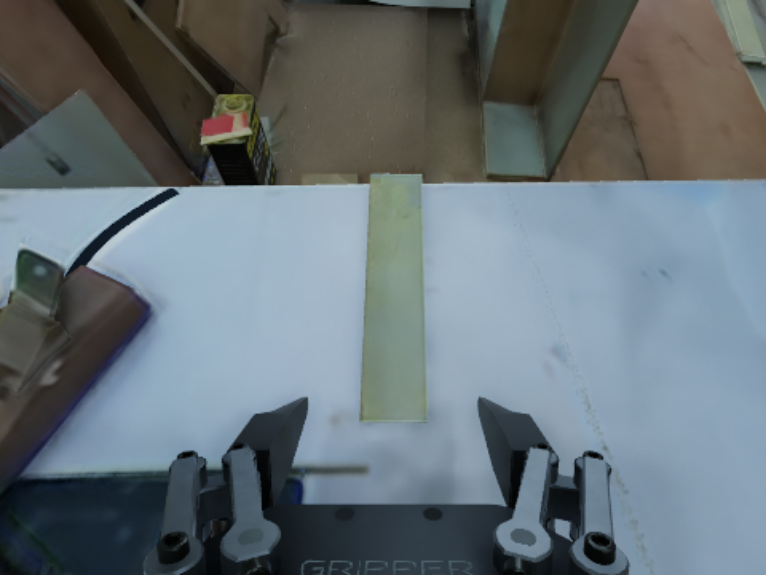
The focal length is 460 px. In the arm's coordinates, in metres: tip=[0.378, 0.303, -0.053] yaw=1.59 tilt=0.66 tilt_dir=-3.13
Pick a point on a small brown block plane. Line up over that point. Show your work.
Small brown block plane: pixel (61, 341)
Where the gripper would land: (393, 407)
Offset right in the picture ≈ -0.145 m
Offset up in the picture ≈ 0.022 m
Picture right, in the arm's axes = (cos(yaw), sin(yaw)) = (cos(1.59), sin(1.59)) = (-0.019, 1.000)
Picture up, in the arm's axes = (-sin(yaw), cos(yaw)) = (-1.000, -0.019)
Move = offset right × picture right + offset up × picture up = -0.145 × (-0.019, 1.000) + 0.022 × (-1.000, -0.019) = (-0.019, -0.145) m
Goal = tip + move = (0.378, 0.303) + (-0.019, -0.145) = (0.359, 0.158) m
Distance to move = √((-0.019)² + (-0.145)²) = 0.146 m
Lined up to begin with (within 0.02 m)? 0.146 ≥ 0.02, so no
